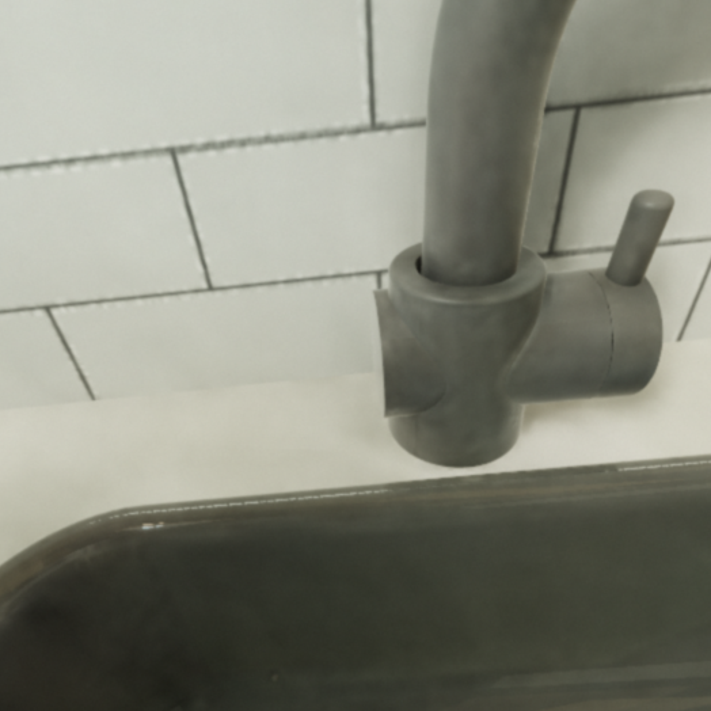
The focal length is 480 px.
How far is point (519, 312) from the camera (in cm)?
9.9
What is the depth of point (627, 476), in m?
0.11
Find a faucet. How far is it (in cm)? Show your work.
Pixel: (483, 369)
Opposite edges: (373, 354), (611, 354)
Size in the image = 611 - 373 = 238 px
True size ≈ 5.2 cm
Depth = focal length * true size / size in the image = 480 * 5.2 / 238 = 10.5 cm
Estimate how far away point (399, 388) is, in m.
0.11
